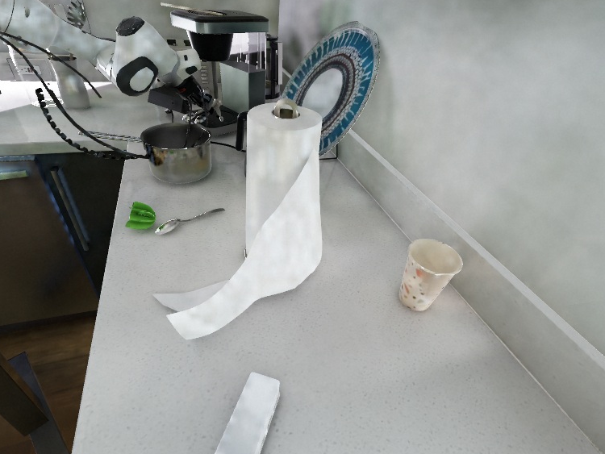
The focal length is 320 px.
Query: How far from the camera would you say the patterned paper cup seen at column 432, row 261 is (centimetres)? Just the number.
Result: 58.3
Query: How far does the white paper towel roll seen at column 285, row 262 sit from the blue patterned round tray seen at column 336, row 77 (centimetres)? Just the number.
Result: 65.1
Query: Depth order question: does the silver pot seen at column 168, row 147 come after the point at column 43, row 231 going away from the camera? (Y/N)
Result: N
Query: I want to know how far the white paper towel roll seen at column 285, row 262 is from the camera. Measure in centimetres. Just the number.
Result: 48.4
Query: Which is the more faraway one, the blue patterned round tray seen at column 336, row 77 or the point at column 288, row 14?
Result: point at column 288, row 14
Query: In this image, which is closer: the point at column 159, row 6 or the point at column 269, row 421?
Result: point at column 269, row 421
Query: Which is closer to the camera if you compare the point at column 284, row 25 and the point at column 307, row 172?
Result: point at column 307, row 172
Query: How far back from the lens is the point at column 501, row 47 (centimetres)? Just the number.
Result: 50.3
